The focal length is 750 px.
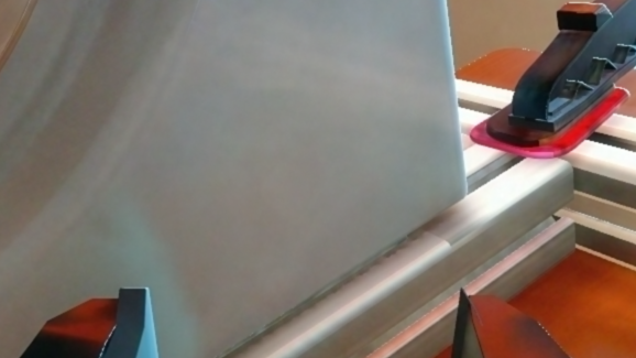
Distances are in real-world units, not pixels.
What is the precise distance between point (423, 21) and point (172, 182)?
0.284 feet

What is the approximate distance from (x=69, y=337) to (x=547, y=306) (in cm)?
19.0

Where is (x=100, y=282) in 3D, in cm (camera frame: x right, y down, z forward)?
(-5.1, 2.4, 17.4)

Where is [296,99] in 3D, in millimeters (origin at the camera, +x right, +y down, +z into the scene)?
(-6, -21, 194)

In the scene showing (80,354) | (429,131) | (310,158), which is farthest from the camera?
(429,131)

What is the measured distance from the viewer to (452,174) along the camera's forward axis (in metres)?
0.239

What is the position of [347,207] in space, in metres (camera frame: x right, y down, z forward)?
(0.008, 0.008, 0.215)

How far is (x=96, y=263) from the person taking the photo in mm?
172

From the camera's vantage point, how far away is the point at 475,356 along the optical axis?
111 mm

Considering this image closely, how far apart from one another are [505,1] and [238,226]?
0.388m

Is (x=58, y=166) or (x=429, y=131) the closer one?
(x=58, y=166)

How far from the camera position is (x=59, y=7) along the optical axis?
0.591ft

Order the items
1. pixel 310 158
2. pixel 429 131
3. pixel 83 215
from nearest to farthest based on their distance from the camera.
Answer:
1. pixel 83 215
2. pixel 310 158
3. pixel 429 131

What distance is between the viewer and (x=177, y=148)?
0.580ft

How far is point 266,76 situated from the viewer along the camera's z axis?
18.6 centimetres

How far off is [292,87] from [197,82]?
0.090 feet

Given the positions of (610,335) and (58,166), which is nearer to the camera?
(58,166)

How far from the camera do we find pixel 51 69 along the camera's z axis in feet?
0.595

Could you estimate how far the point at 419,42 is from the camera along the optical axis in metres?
0.215

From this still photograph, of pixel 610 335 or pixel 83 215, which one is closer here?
pixel 83 215

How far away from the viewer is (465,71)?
454 millimetres

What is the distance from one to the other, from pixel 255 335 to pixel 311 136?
5.8 cm
